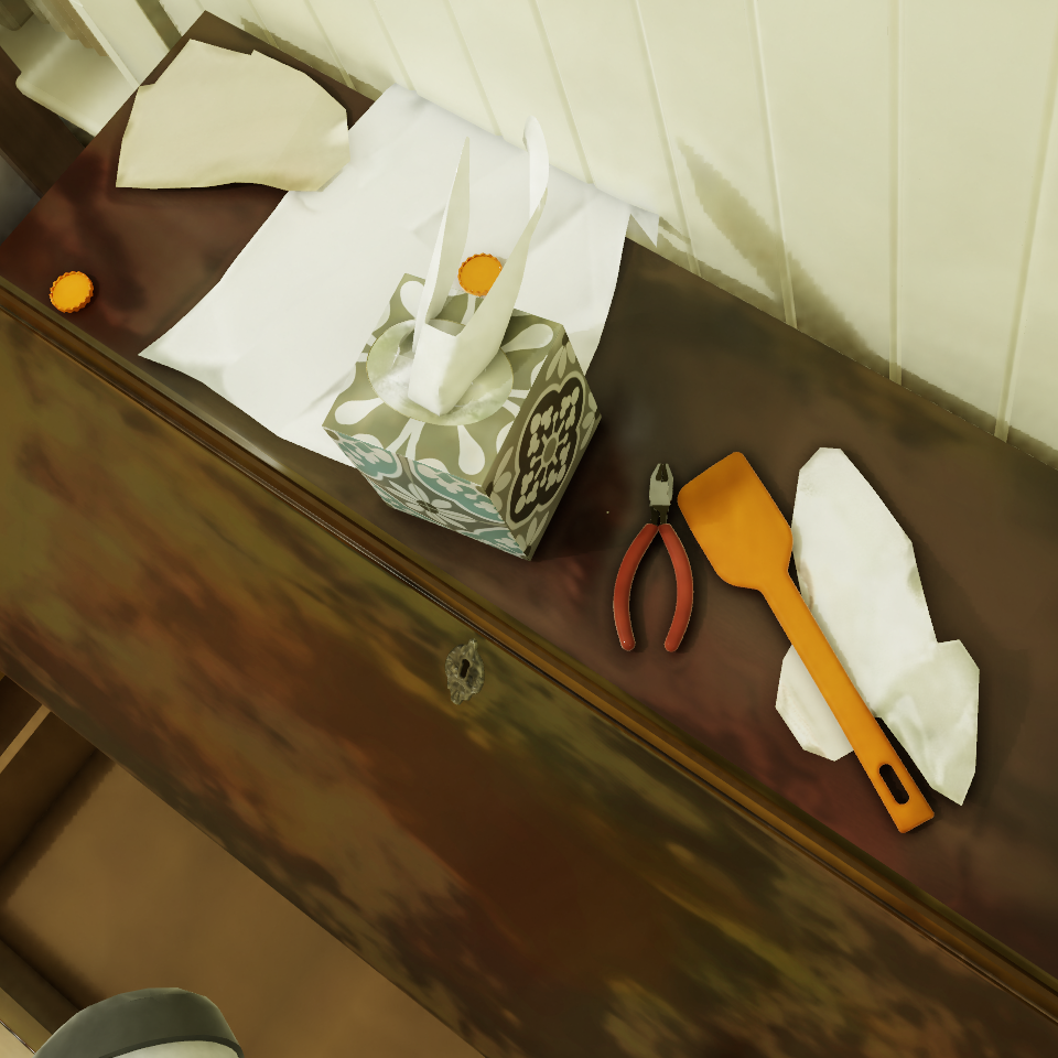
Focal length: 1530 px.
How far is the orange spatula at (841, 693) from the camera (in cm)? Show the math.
Physical span ≈ 25.7 cm
Endpoints: (705, 471), (921, 823)
Span in the image = √((921 - 705)² + (823 - 471)²) = 413 px
Distance from the camera = focal length · physical span / span in the image = 1530 · 25.7 / 413 = 95.2 cm
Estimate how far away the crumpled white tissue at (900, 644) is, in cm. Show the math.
Physical span ≈ 21.9 cm
Endpoints: (799, 471), (975, 772)
Span in the image = √((975 - 799)² + (772 - 471)²) = 349 px
Distance from the camera = focal length · physical span / span in the image = 1530 · 21.9 / 349 = 96.0 cm
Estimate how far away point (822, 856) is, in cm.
90.1
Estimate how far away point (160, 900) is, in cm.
148.4
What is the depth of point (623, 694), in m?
0.953
